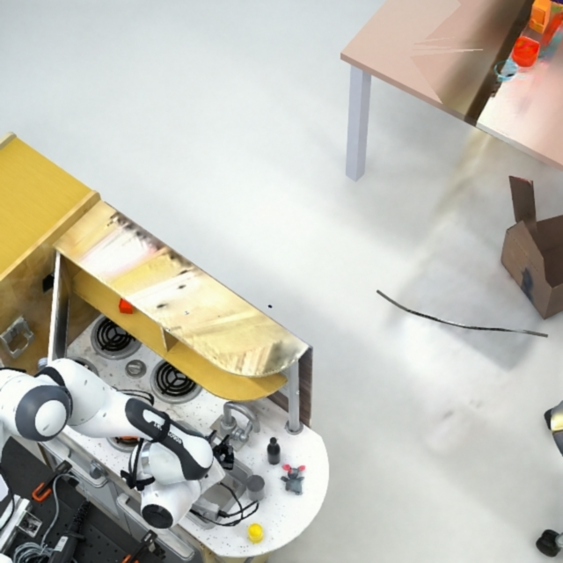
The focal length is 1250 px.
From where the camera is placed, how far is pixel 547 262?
3970mm

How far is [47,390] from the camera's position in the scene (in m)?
2.300

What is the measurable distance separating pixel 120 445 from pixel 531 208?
1.482 m

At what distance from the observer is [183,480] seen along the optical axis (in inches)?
102.46

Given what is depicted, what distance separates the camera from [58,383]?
2372 millimetres

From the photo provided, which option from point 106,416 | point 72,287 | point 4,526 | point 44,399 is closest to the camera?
point 44,399

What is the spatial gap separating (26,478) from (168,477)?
0.428 meters

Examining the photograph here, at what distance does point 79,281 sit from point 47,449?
47.9 centimetres

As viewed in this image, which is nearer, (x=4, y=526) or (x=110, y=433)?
(x=110, y=433)

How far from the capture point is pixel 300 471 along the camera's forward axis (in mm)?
2998

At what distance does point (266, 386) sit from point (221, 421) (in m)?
0.210

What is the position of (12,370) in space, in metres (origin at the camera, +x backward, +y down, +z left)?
(-2.389, 0.170, 0.512)

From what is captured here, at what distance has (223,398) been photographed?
9.332 ft

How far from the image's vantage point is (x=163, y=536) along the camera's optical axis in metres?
3.065

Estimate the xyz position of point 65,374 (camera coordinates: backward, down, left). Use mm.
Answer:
(-2388, 177, 411)

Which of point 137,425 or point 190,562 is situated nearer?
point 137,425

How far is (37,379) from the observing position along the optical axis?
2.355 m
